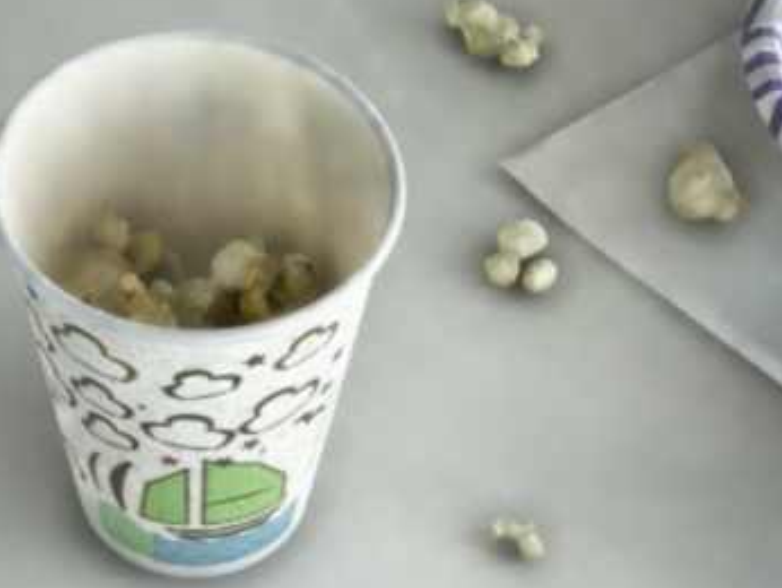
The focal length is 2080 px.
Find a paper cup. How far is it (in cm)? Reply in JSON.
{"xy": [240, 417], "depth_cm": 44.9}
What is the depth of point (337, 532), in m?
0.525
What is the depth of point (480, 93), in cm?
62.5
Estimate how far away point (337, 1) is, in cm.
64.6
